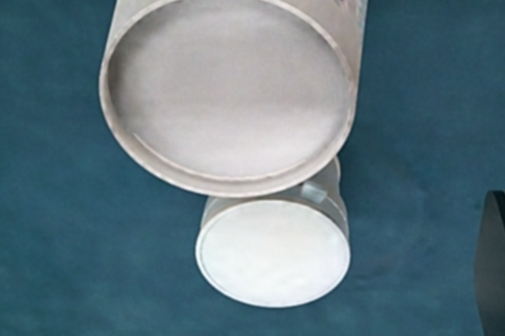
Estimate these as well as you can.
With respect to the gripper tips, the lateral displacement of the spot at pixel <313, 20> is 17 mm right.
The fingertips would draw level with the spot at pixel <313, 20> after a forward move of 35 mm.
To grasp the spot at pixel <413, 39>, the jaws have to slide right.
The spot at pixel <413, 39> appears at a camera distance of 259 mm.
